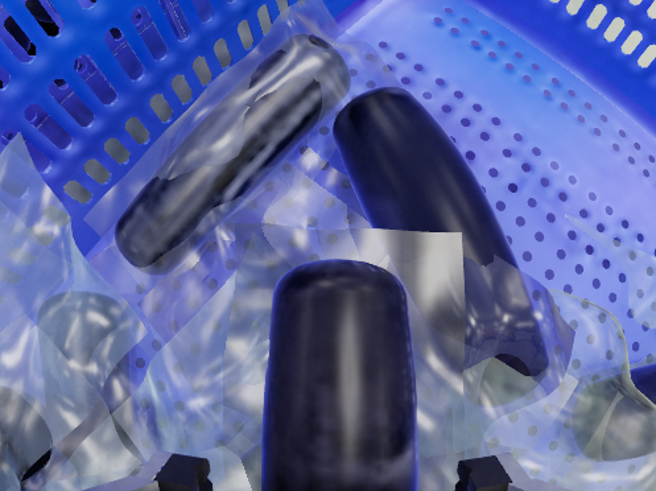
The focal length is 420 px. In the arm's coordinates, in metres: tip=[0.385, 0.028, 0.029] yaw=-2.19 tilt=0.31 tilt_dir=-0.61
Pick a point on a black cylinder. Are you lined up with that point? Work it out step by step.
Black cylinder: pixel (396, 161)
Spot straight below the gripper: (334, 472)
Offset right in the image ≈ 0.023 m
Offset up in the image ≈ 0.109 m
Image right, in the arm's axes = (cos(yaw), sin(yaw)) = (cos(-2.19), sin(-2.19)) = (-0.580, -0.814)
Image up, in the arm's axes = (-sin(yaw), cos(yaw)) = (0.814, -0.580)
Move = offset right * image right + offset up * image up = 0.023 * (-0.580, -0.814) + 0.109 * (0.814, -0.580) = (0.075, -0.082) m
Goal = tip + move = (0.385, 0.028) + (0.075, -0.082) = (0.460, -0.054) m
Distance to move = sqrt(0.075^2 + (-0.082)^2) = 0.111 m
Lined up (within 0.02 m)? 0.111 >= 0.02, so no
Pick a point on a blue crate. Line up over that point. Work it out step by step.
Blue crate: pixel (520, 54)
Spot straight below the gripper: (334, 472)
Offset right in the image ≈ 0.115 m
Offset up in the image ≈ 0.207 m
Image right, in the arm's axes = (cos(yaw), sin(yaw)) = (cos(-2.19), sin(-2.19)) = (-0.580, -0.814)
Image up, in the arm's axes = (-sin(yaw), cos(yaw)) = (0.814, -0.580)
Move = offset right * image right + offset up * image up = 0.115 * (-0.580, -0.814) + 0.207 * (0.814, -0.580) = (0.102, -0.214) m
Goal = tip + move = (0.385, 0.028) + (0.102, -0.214) = (0.487, -0.186) m
Distance to move = sqrt(0.102^2 + (-0.214)^2) = 0.237 m
Lined up already (within 0.02 m)? 0.237 >= 0.02, so no
